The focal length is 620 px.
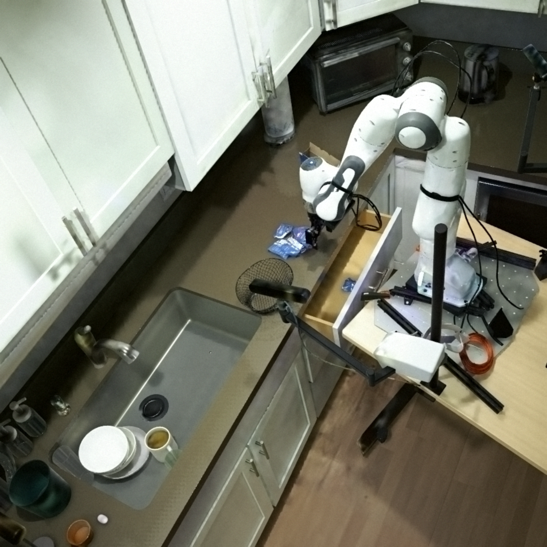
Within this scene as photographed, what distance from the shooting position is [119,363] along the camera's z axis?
2.087 meters

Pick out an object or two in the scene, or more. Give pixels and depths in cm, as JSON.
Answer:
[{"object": "headset", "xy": [408, 358], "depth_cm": 159.9}, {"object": "cabinet door", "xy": [209, 53], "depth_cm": 176.9}, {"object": "white dish", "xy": [103, 445], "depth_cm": 201.5}, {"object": "dark green container", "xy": [31, 482], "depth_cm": 175.8}]

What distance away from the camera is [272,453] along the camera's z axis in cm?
228.8

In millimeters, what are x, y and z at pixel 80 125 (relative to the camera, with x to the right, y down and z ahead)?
(-445, -341, 1422)

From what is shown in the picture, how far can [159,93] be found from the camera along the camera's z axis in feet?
5.286

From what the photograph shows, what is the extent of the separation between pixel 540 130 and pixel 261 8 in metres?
1.240

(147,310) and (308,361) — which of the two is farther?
(308,361)

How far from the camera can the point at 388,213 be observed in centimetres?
276.0

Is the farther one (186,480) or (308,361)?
(308,361)

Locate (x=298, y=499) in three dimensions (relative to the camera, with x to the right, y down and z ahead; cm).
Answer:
(10.7, 95.0, 258.9)

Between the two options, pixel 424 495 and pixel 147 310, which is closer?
pixel 147 310

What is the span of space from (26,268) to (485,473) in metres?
2.010

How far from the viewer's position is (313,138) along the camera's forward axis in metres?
2.641

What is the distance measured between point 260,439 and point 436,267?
1007mm

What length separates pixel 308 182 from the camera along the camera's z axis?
1.902m

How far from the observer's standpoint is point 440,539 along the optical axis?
240.4 cm

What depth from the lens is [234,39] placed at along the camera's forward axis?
185.9 centimetres

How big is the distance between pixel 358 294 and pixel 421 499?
96.8 cm
